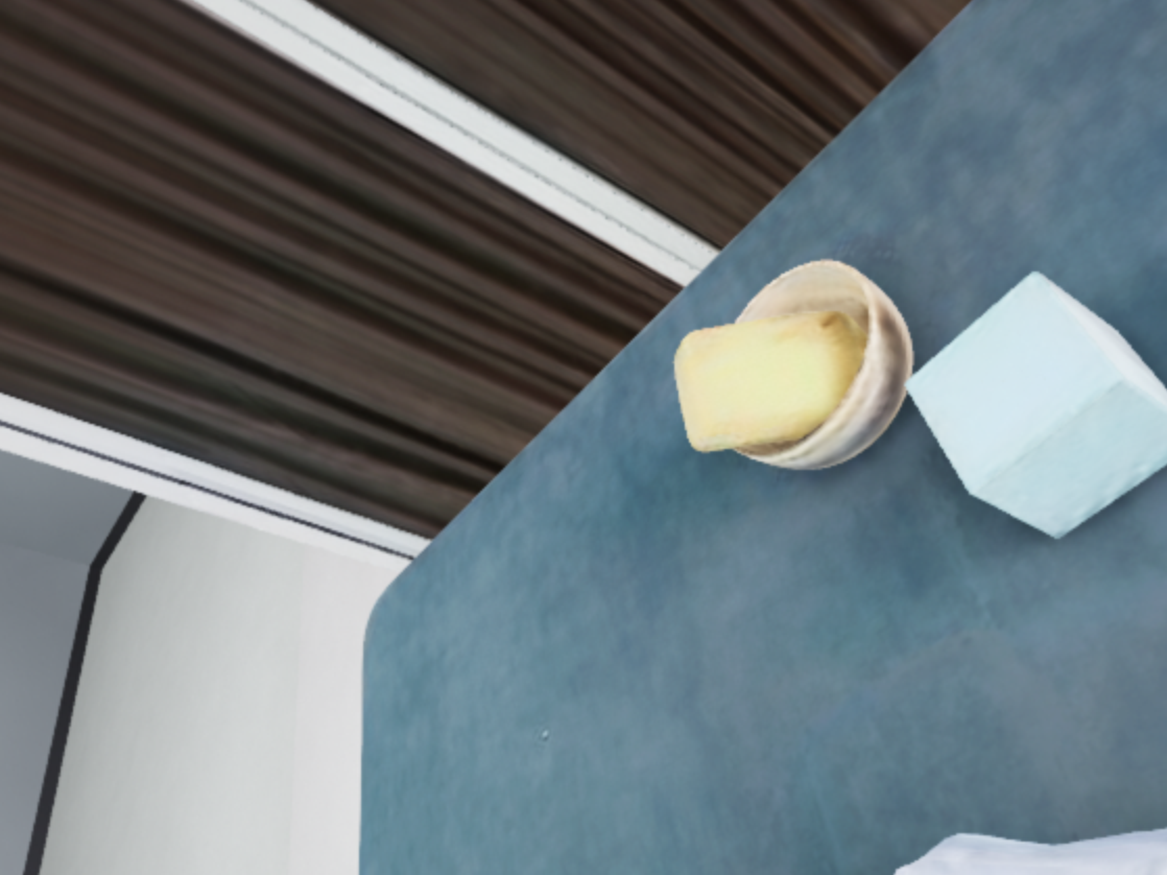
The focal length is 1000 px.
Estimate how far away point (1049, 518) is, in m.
0.43
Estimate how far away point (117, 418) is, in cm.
117.2
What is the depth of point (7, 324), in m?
1.05
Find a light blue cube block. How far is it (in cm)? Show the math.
Position in the image: (1032, 441)
Edges: (970, 325), (1116, 497)
Apparent span = sqrt((1116 - 970)^2 + (497 - 325)^2) = 226 px
Physical span: about 9.5 cm
Depth = focal length * physical span / apparent span = 1000 * 9.5 / 226 = 42.0 cm
